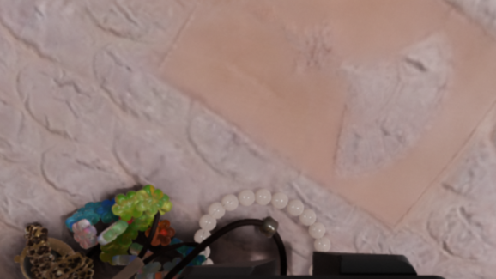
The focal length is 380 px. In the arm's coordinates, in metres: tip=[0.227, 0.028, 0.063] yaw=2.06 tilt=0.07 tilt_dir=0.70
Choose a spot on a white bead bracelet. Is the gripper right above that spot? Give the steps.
White bead bracelet: at (295, 205)
Going straight down, the gripper lands at: (294, 251)
Error right in the image ≈ 0.001 m
Error up in the image ≈ 0.027 m
Image right, in the arm's axes = (cos(yaw), sin(yaw)) = (cos(2.06), sin(2.06)) = (-0.470, 0.883)
Image up, in the arm's axes = (-sin(yaw), cos(yaw)) = (-0.883, -0.470)
Move = error right × image right + error up × image up = 0.001 × (-0.470, 0.883) + 0.027 × (-0.883, -0.470) = (-0.024, -0.012) m
Goal = tip + move = (0.227, 0.028) + (-0.024, -0.012) = (0.203, 0.016) m
Distance to move = √((-0.024)² + (-0.012)²) = 0.027 m
Lined up (within 0.02 m)? 0.027 ≥ 0.02, so no
